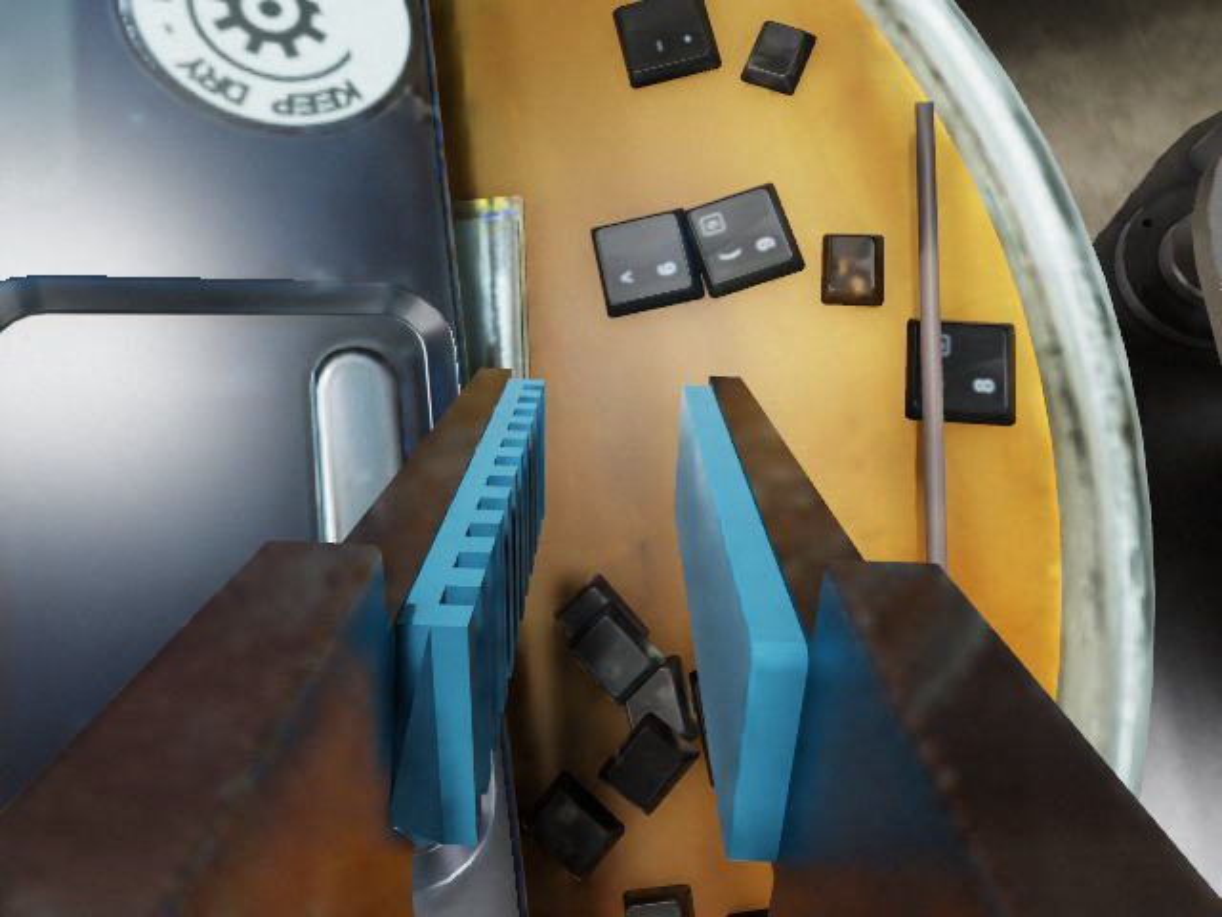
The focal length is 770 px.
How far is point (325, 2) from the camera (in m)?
0.12
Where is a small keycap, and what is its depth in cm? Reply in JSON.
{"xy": [674, 711], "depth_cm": 12.3}
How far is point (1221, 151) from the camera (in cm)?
29.7
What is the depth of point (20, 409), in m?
0.09
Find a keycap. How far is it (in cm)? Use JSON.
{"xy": [728, 260], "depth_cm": 13.7}
